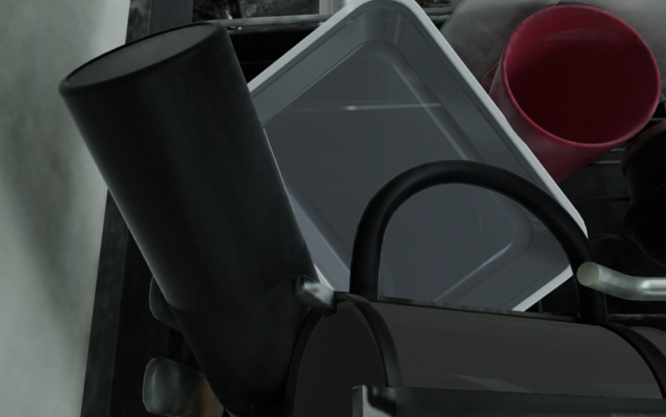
The metal wire rack seen at [651, 290] and the spot at [282, 352] differ in depth, and the closer of them is the metal wire rack seen at [651, 290].
The z-distance from the camera to the spot at [84, 154] is 38.2 cm.
The camera depth at the spot at [231, 121] is 25.4 cm.
Of the black tumbler seen at [245, 326] and the red cup seen at [544, 83], the camera is farther from the red cup.
